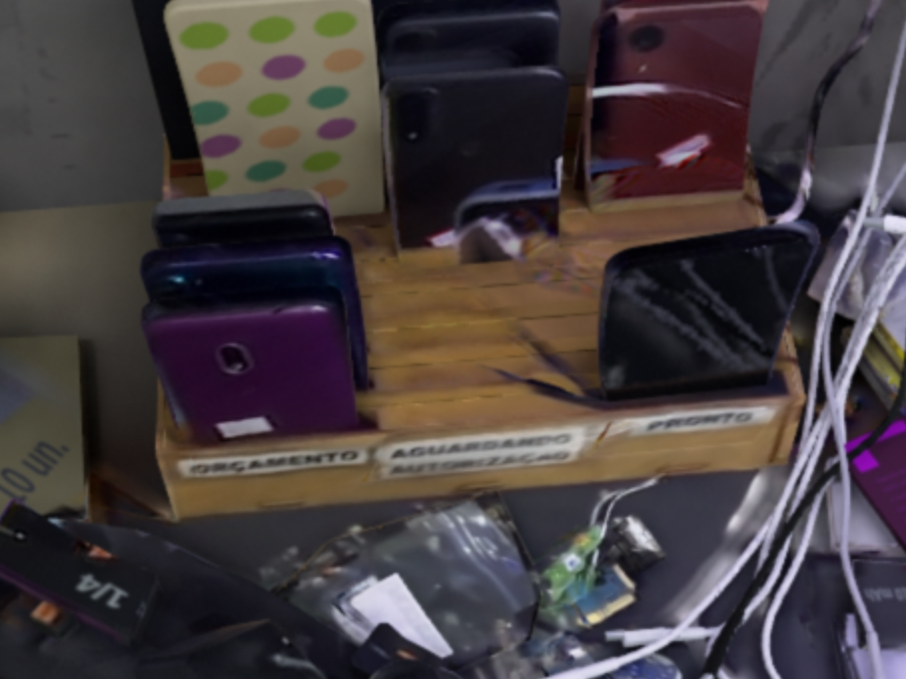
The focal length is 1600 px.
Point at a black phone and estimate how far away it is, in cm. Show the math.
Pixel: (450, 166)
Endpoints: (387, 174), (562, 160)
Apparent size = √((562 - 387)² + (174 - 160)²) = 176 px
Actual size ≈ 7.6 cm
Depth = focal length × actual size / apparent size = 1600 × 7.6 / 176 = 69.1 cm
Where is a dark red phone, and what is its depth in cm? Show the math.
Pixel: (677, 136)
Endpoints: (584, 107), (750, 107)
Apparent size = 750 - 584 = 166 px
Actual size ≈ 7.6 cm
Depth = focal length × actual size / apparent size = 1600 × 7.6 / 166 = 73.3 cm
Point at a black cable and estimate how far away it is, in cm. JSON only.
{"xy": [715, 668], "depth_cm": 67.4}
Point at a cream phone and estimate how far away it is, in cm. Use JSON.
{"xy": [254, 66], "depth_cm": 67.8}
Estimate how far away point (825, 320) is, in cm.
75.5
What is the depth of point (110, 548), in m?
0.68
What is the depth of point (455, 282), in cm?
73.8
